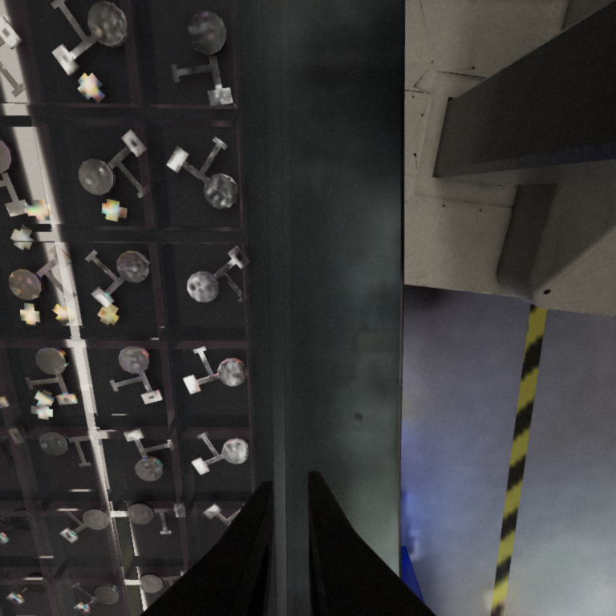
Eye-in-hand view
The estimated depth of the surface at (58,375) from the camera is 16.2 cm.
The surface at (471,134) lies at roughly 50.0 cm from the camera.
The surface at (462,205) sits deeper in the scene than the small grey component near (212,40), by 52.1 cm.
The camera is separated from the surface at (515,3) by 56.1 cm.
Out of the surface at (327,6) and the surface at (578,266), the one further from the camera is the surface at (578,266).
